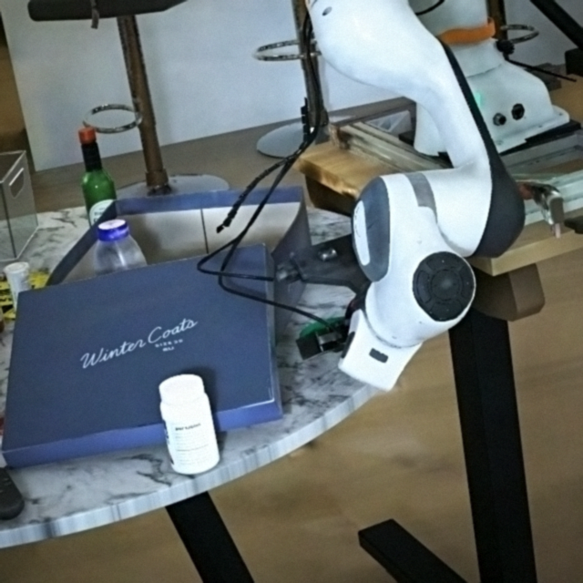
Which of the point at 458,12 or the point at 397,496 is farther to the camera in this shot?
the point at 397,496

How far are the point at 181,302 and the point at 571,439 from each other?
5.042 ft

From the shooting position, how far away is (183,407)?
1.82 metres

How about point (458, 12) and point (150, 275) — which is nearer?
point (150, 275)

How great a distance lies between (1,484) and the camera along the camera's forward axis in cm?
185.9

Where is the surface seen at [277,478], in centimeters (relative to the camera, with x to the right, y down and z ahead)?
(-2.8, 36.8, 341.4)

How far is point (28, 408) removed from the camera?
6.397ft

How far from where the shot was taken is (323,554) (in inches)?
122.80

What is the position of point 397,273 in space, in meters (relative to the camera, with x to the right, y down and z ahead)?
(0.110, -0.018, 1.794)

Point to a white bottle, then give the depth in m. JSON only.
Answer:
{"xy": [185, 433], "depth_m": 1.827}

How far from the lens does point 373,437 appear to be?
3.52 metres

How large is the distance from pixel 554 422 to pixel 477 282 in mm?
1242

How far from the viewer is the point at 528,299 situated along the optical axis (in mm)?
2203

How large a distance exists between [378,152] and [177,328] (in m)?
0.66

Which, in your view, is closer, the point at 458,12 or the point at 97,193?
the point at 458,12

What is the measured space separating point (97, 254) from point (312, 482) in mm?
1254

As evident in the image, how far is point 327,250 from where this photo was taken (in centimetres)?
193.1

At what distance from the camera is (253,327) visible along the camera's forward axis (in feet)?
6.44
